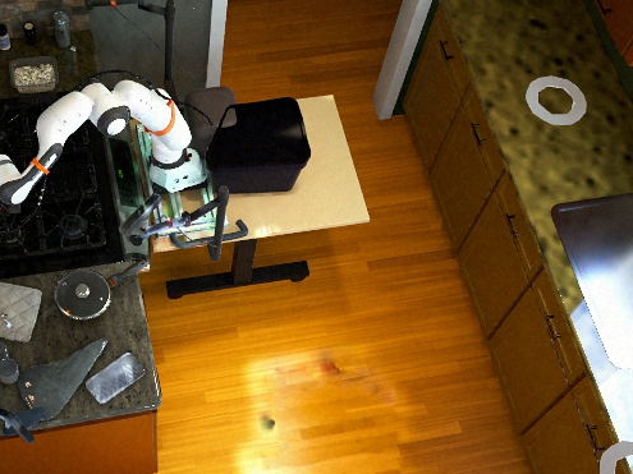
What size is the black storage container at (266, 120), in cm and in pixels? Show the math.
Physical span ≈ 34.7 cm
Edges: (213, 135), (305, 129)
Apparent span = √((305 - 213)² + (135 - 129)²) = 92 px
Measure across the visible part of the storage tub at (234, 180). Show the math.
Physical span ≈ 33.7 cm
Edges: (209, 178), (297, 177)
Apparent span = √((297 - 209)² + (178 - 177)²) = 88 px
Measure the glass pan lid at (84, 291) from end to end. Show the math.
Physical span ≈ 18.8 cm
Edges: (64, 312), (100, 276)
Apparent span = √((100 - 64)² + (312 - 276)²) = 51 px
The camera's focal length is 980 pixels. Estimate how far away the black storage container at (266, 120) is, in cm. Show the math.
Distance = focal length × physical span / apparent span = 980 × 34.7 / 92 = 369.6 cm
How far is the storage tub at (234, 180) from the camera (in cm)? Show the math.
Distance = focal length × physical span / apparent span = 980 × 33.7 / 88 = 375.3 cm
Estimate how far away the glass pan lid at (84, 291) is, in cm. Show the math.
Distance = focal length × physical span / apparent span = 980 × 18.8 / 51 = 361.3 cm
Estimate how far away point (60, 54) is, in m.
3.95
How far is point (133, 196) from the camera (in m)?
3.72
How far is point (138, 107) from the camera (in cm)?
326.5
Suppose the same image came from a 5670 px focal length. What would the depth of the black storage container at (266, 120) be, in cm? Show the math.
Distance = focal length × physical span / apparent span = 5670 × 34.7 / 92 = 2138.6 cm
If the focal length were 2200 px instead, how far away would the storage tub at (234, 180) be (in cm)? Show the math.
Distance = focal length × physical span / apparent span = 2200 × 33.7 / 88 = 842.5 cm
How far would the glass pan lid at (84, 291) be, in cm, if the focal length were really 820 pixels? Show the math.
Distance = focal length × physical span / apparent span = 820 × 18.8 / 51 = 302.3 cm
